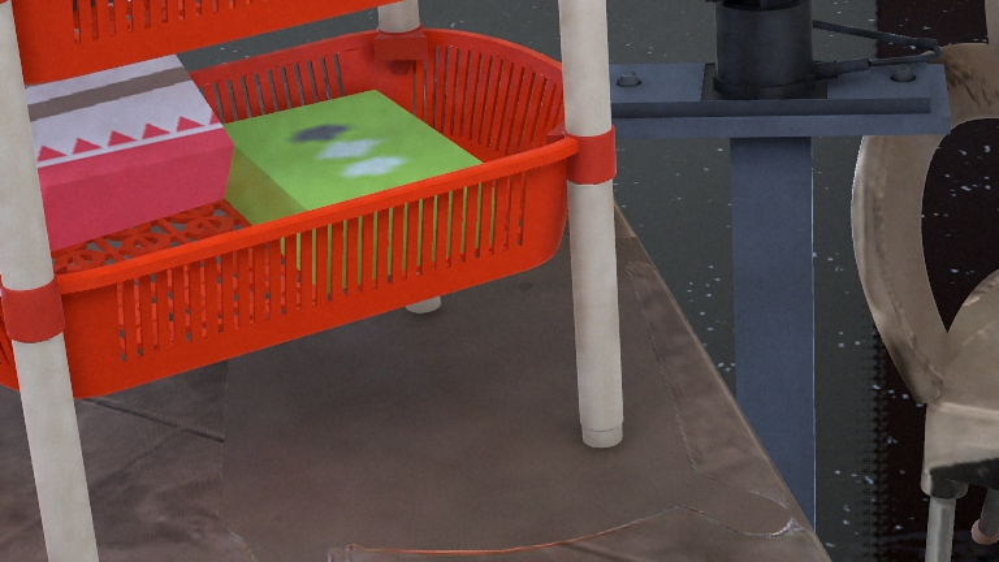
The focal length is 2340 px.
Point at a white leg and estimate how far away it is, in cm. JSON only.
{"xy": [46, 359], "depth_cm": 95.2}
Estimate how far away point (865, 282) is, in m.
1.715
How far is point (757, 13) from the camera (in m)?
1.462
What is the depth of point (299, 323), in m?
1.028
